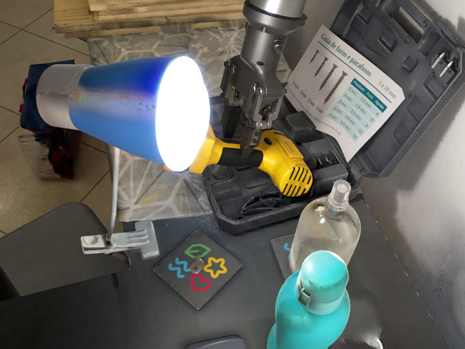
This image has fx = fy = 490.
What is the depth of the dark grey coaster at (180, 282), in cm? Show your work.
Actual span ≈ 8.6 cm
Opposite edges: (175, 291), (218, 245)
Span in pixels = sqrt((218 - 175)^2 + (291 - 245)^2) = 63 px
Depth = focal length * actual span / span in pixels = 490 * 8.6 / 63 = 66.9 cm
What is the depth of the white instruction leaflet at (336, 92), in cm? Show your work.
Actual span ≈ 13.5 cm
Opposite edges: (312, 121), (366, 58)
Span in pixels = sqrt((366 - 312)^2 + (121 - 58)^2) = 83 px
Depth = focal length * actual span / span in pixels = 490 * 13.5 / 83 = 79.7 cm
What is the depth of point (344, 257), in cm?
58.2
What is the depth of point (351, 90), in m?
0.771
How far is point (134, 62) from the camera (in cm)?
39.1
